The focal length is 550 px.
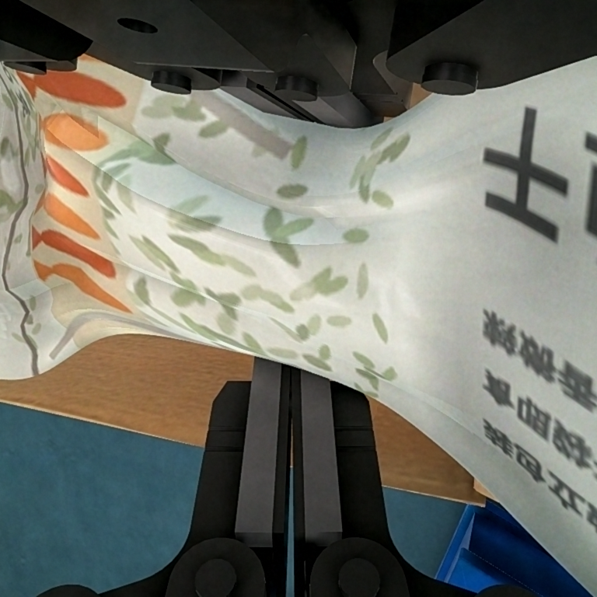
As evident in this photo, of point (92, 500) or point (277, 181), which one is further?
point (92, 500)

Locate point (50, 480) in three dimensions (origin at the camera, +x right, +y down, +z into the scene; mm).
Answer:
(-177, 130, 395)

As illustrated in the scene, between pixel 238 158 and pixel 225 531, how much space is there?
0.055 metres

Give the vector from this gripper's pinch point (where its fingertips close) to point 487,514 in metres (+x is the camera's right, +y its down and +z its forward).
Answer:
(0.092, 0.082, 0.161)

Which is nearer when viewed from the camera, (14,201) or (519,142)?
(519,142)

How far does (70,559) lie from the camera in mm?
401

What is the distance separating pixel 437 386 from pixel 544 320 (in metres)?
0.017

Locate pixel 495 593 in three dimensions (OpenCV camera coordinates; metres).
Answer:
(0.024, 0.036, 0.067)

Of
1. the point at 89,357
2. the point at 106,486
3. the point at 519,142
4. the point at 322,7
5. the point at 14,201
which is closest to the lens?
the point at 322,7

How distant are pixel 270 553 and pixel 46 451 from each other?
1.206 ft

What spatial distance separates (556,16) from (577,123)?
0.035m

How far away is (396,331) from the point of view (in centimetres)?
7.4

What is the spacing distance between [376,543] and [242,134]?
0.062m

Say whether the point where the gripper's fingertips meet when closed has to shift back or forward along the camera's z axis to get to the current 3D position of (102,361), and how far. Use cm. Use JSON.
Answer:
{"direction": "forward", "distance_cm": 18.2}

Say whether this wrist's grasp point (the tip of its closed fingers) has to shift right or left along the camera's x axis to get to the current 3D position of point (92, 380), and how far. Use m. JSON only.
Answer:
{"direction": "left", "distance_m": 0.097}

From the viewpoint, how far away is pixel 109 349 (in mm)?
302

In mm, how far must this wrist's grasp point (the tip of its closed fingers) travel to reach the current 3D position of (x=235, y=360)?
181

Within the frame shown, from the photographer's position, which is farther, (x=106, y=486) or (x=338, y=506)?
(x=106, y=486)

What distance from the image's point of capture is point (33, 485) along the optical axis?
1.321 ft

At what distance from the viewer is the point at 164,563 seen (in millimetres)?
366

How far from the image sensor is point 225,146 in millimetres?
86

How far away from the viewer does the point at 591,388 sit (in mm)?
69

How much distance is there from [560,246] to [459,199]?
0.53 inches

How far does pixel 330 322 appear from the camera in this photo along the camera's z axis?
0.251ft

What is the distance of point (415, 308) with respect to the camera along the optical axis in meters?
0.071

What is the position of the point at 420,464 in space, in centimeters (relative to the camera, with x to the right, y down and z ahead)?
(4.3, 5.8, 19.4)

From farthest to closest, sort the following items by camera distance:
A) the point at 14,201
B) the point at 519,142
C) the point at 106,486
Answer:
the point at 106,486 > the point at 14,201 > the point at 519,142
